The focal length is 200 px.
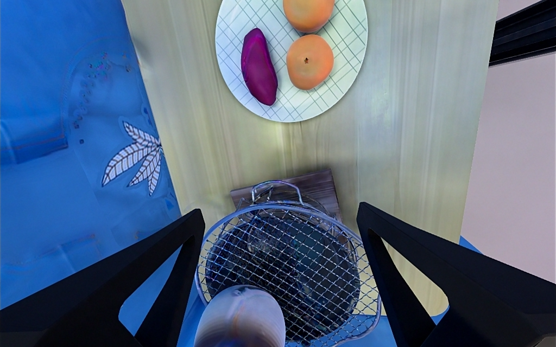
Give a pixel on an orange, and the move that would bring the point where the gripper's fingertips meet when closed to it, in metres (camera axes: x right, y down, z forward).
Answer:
[307,70], offset (0.042, -0.176, 0.184)

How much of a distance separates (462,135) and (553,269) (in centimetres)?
159.3

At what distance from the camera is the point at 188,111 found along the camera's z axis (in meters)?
0.409

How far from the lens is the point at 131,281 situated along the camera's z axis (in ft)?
0.208

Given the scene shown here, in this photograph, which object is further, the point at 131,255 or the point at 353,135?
the point at 353,135

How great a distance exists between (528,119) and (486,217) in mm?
524

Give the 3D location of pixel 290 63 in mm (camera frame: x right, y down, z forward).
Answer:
(18, -166, 306)

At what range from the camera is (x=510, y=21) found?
449mm

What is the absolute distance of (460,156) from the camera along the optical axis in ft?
1.193

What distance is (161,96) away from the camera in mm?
407

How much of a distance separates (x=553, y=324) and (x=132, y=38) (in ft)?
1.807

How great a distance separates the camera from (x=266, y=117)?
379 millimetres

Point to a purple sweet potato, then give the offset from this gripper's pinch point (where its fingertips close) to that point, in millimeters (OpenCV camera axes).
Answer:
(254, 58), offset (-37, -201, 198)

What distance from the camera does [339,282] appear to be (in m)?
0.333

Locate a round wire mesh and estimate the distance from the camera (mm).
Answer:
(200,291), 304 mm

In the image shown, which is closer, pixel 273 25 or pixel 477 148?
pixel 273 25

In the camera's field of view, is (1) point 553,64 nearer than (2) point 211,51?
No

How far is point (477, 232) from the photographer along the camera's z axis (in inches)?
45.17

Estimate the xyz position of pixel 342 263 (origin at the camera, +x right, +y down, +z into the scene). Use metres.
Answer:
(0.102, 0.142, 0.321)

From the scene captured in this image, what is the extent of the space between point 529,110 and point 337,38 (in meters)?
1.228
